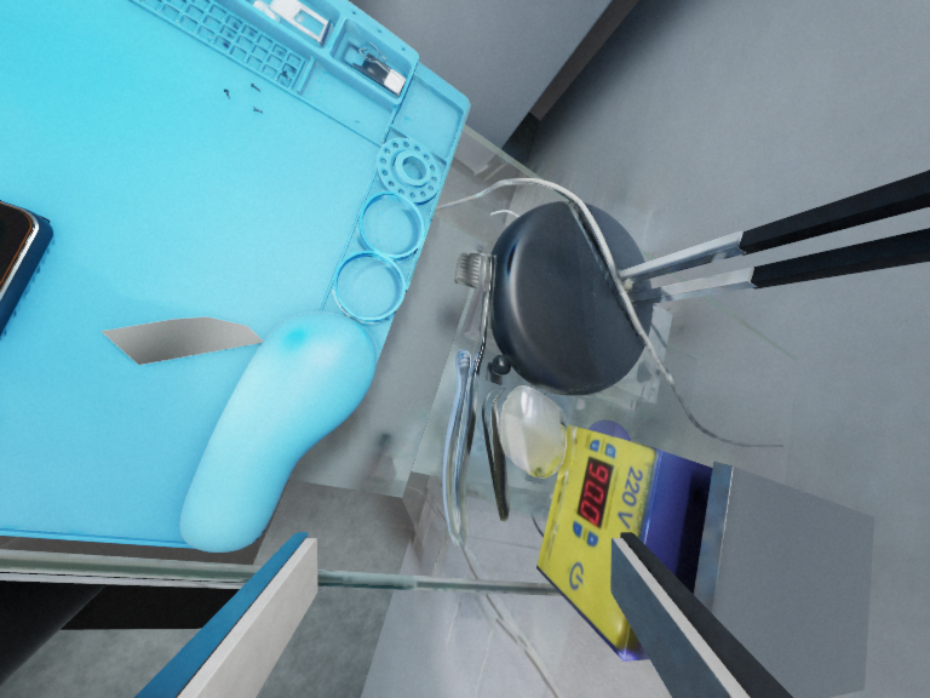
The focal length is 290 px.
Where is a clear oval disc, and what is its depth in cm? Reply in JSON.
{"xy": [545, 451], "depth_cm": 20.3}
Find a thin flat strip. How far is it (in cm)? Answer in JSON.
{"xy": [216, 338], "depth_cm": 14.1}
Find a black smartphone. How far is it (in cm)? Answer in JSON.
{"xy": [40, 228], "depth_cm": 11.6}
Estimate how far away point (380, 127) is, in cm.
17.8
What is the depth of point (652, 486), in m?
0.157
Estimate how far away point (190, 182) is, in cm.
14.1
